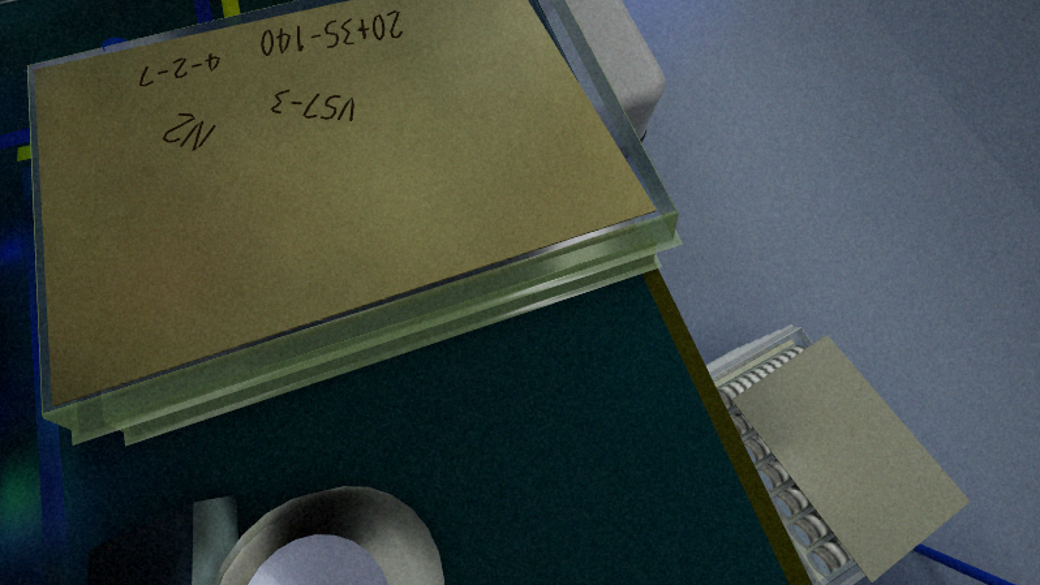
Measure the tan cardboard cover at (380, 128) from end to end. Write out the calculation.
Actual size ≈ 34.9 cm
Opposite edges: (43, 238), (569, 67)
Apparent size = sqrt((569 - 43)^2 + (238 - 67)^2) = 553 px
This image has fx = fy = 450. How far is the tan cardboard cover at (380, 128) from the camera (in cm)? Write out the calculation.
Distance from the camera = focal length * actual size / apparent size = 450 * 34.9 / 553 = 28.4 cm
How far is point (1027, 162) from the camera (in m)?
1.278
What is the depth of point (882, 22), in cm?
143.4
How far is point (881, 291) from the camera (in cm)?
115.6
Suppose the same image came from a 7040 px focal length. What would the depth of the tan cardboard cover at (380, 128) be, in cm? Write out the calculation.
Distance from the camera = focal length * actual size / apparent size = 7040 * 34.9 / 553 = 444.3 cm
